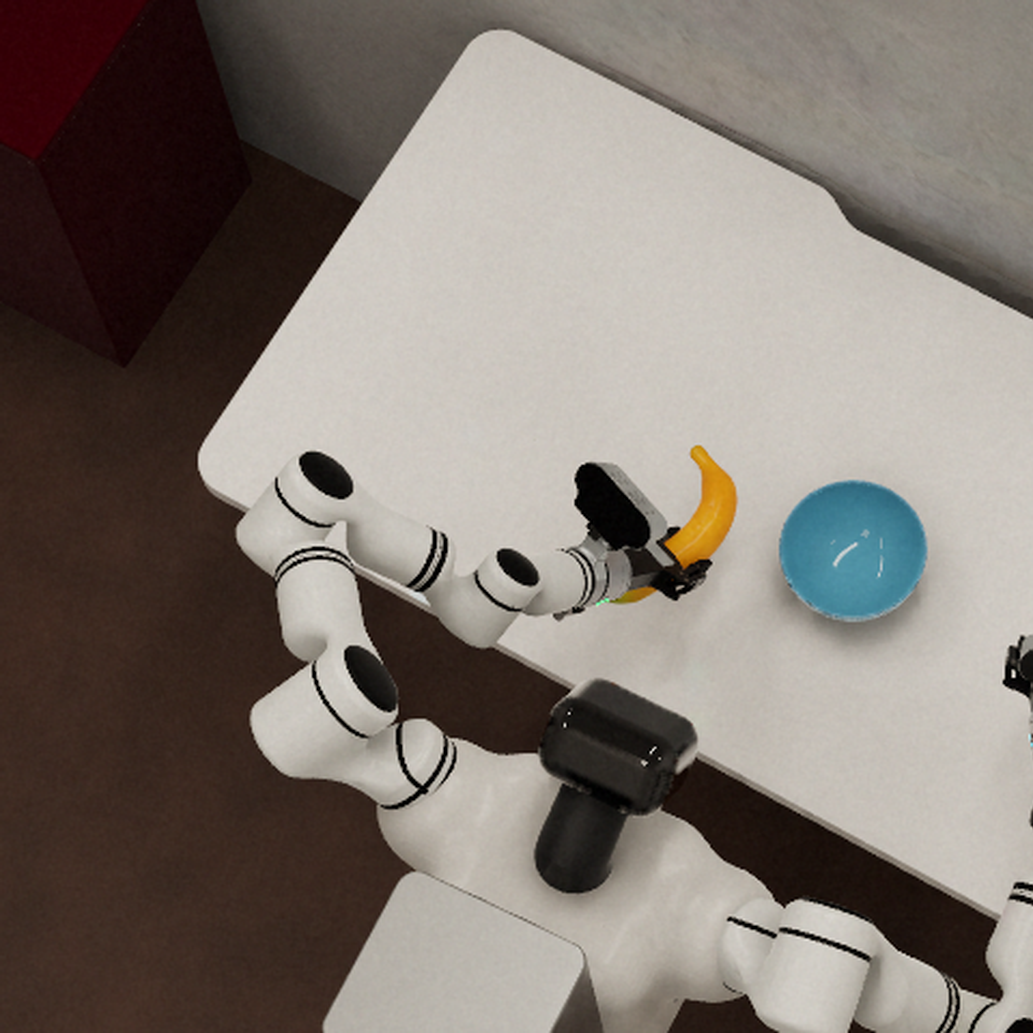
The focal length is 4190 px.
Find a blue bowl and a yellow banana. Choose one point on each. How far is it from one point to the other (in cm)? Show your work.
Blue bowl: at (853, 534), depth ≈ 422.5 cm
Yellow banana: at (687, 547), depth ≈ 409.6 cm
Offset across the image ≈ 16.7 cm
Depth offset = 422.5 - 409.6 = 12.9 cm
Straight-line distance = √(offset across the image² + depth offset²) = √(16.7² + 12.9²) = 21.1 cm
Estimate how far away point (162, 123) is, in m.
4.888
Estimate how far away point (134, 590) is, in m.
5.052
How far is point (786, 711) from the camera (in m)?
4.171
